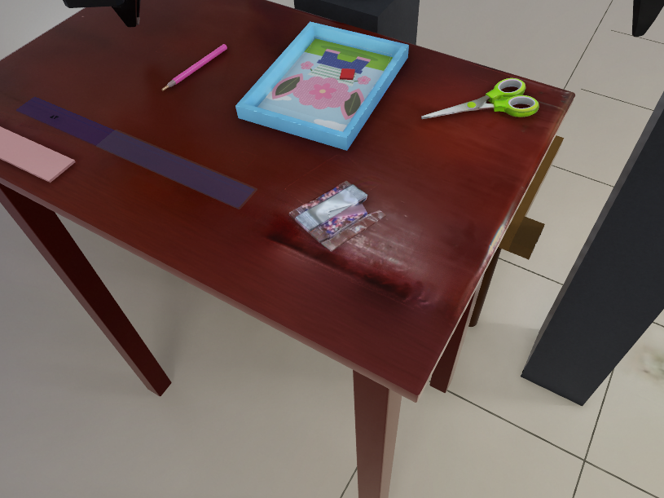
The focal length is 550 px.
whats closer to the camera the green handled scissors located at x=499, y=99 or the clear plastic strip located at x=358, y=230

The clear plastic strip is the nearer one.

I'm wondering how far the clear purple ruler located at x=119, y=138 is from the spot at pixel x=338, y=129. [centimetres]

The distance is about 24.3 centimeters.

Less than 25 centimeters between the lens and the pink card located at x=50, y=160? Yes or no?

No.

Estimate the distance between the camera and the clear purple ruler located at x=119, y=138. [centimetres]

Close to 61.8 centimeters.

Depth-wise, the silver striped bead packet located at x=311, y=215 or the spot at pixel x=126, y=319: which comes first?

The nearer one is the silver striped bead packet located at x=311, y=215.

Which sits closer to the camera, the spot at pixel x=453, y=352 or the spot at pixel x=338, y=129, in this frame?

the spot at pixel x=338, y=129

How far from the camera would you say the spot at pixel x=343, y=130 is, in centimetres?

I'd say 61.0 centimeters.

